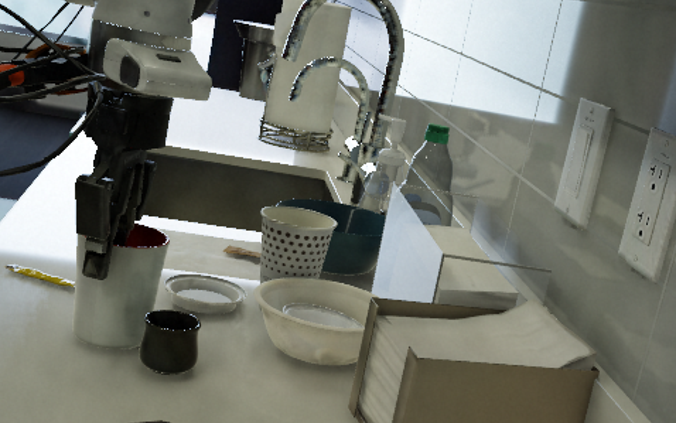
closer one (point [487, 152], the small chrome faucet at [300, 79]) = Point [487, 152].
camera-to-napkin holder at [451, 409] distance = 80.5 centimetres.
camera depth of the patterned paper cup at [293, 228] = 110.7 centimetres.
